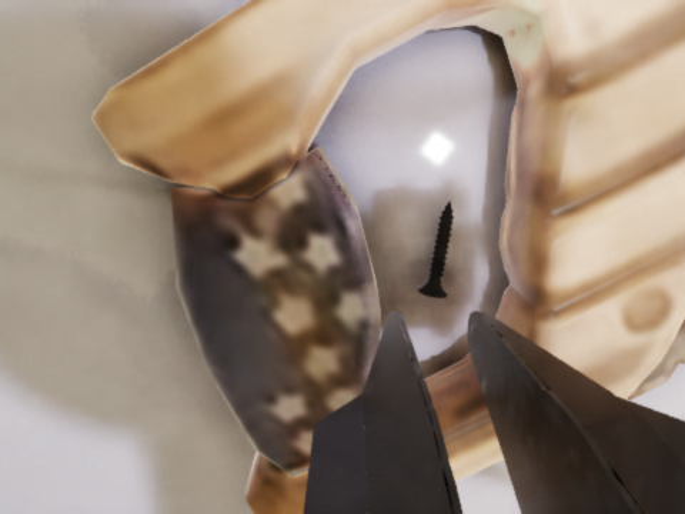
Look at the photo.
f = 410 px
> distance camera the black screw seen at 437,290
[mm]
The black screw seen at 437,290 lies at roughly 102 mm from the camera.
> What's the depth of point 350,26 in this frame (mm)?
From the viewpoint of this photo, point 350,26 is 67 mm away.
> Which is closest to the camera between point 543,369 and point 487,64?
For point 543,369 versus point 487,64, closer to the camera is point 543,369.
